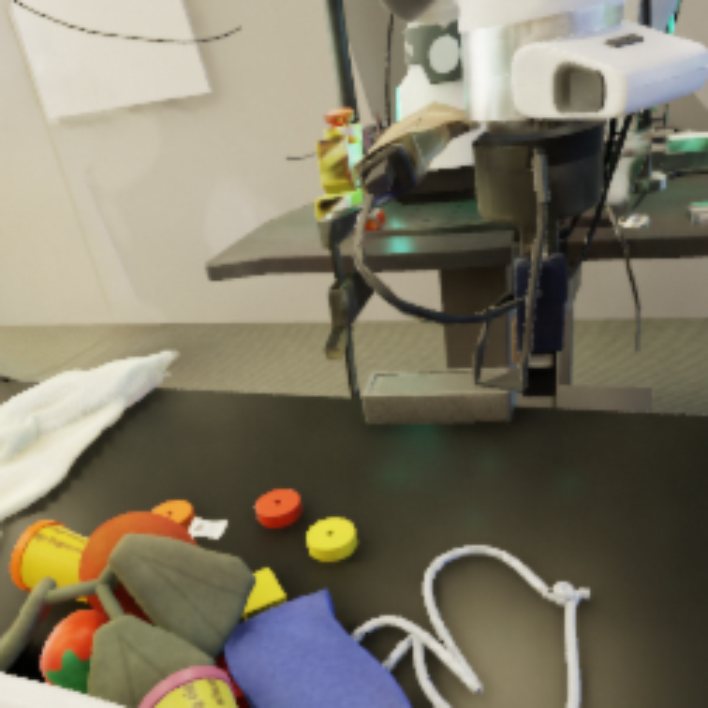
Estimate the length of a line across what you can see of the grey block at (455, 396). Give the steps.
Actual span ≈ 12.7 cm
Edges: (362, 396), (513, 396)
Apparent span = 513 − 362 = 151 px
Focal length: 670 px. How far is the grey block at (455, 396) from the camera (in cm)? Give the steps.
Depth = focal length × actual span ÷ apparent span = 670 × 12.7 ÷ 151 = 56.4 cm
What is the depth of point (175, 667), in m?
0.352
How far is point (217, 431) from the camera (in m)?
0.641
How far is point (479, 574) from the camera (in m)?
0.417
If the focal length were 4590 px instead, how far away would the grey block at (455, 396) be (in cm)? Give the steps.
Depth = focal length × actual span ÷ apparent span = 4590 × 12.7 ÷ 151 = 386.0 cm
